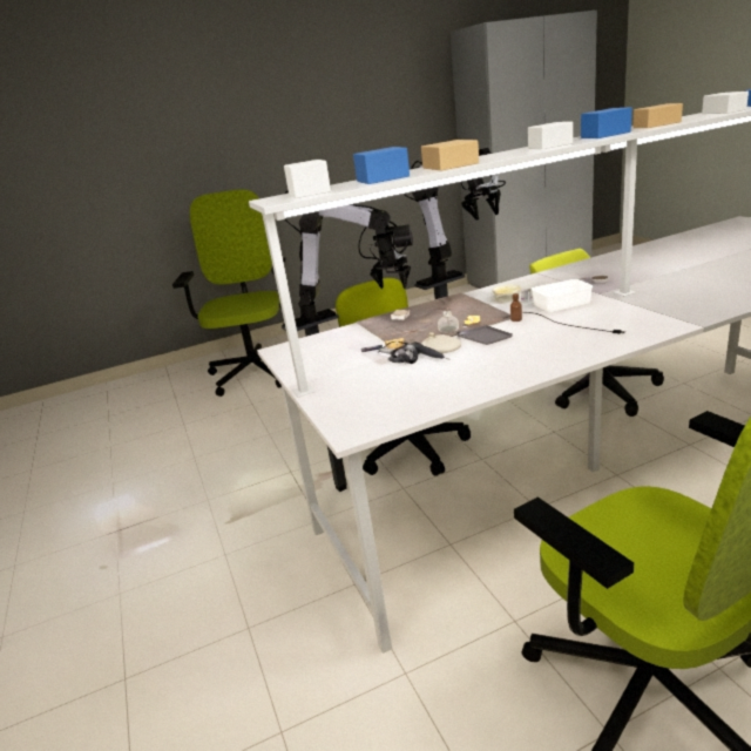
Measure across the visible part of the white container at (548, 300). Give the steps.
True size ~ 19.8 cm
Opposite edges: (534, 301), (591, 289)
Size in the image = sqrt((591 - 534)**2 + (301 - 289)**2) = 58 px
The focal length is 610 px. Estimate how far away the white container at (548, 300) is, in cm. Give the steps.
Distance from the camera = focal length * true size / size in the image = 610 * 19.8 / 58 = 208.2 cm
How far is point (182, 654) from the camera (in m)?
1.967
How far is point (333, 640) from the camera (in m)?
1.939
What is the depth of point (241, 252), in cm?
382.7
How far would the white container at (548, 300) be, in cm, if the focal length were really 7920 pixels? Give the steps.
Distance from the camera = focal length * true size / size in the image = 7920 * 19.8 / 58 = 2703.7 cm
